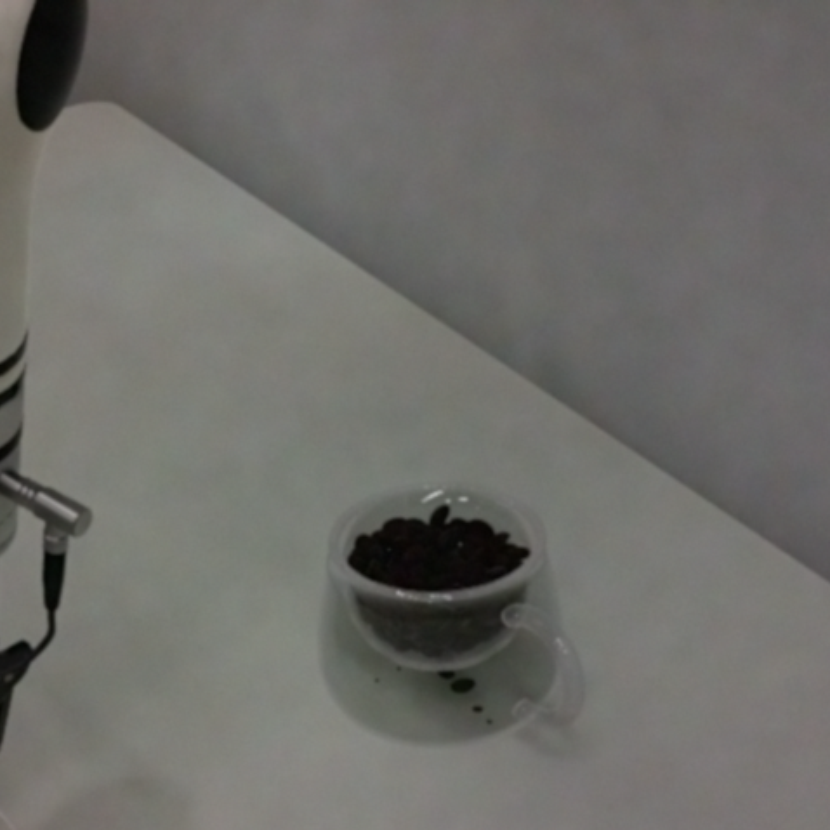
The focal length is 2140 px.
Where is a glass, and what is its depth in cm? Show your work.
Pixel: (410, 679)
Opposite edges: (416, 482), (465, 746)
Size in pixels = √((465 - 416)² + (746 - 482)²) = 269 px
Real size ≈ 12.0 cm
Depth = focal length · real size / size in pixels = 2140 · 12.0 / 269 = 95.5 cm
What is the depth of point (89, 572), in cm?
105.1
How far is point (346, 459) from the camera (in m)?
1.122
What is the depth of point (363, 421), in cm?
115.5
